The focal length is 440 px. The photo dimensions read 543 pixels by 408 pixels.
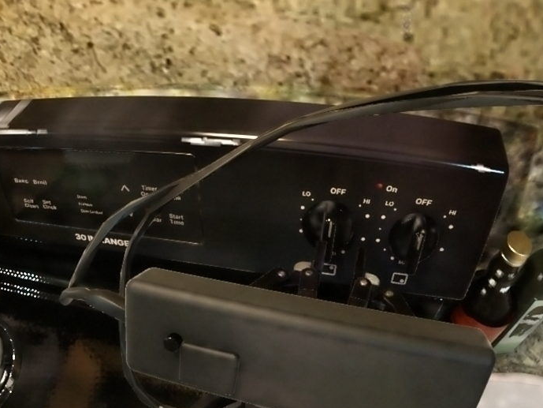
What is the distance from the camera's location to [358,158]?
0.344 m

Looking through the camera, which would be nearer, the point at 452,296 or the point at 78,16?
the point at 78,16

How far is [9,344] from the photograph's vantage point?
536 millimetres

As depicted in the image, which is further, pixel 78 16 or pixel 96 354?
pixel 96 354

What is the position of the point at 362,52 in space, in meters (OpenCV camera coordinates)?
(0.079, -0.127, 0.356)

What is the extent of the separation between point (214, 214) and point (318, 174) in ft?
0.338

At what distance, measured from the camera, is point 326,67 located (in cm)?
37.4

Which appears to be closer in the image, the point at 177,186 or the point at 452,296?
the point at 177,186

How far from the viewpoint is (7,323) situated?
55.0 cm

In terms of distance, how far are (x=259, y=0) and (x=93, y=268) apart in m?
0.407

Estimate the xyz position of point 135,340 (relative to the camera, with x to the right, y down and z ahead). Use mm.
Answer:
(-50, 51, 153)

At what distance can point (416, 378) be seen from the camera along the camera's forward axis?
0.133 meters

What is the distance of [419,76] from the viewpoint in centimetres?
36.3

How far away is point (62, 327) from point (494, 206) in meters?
0.548

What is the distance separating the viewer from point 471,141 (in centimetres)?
34.6

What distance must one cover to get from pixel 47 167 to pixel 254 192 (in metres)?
0.209

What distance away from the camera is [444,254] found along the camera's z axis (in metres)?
0.376
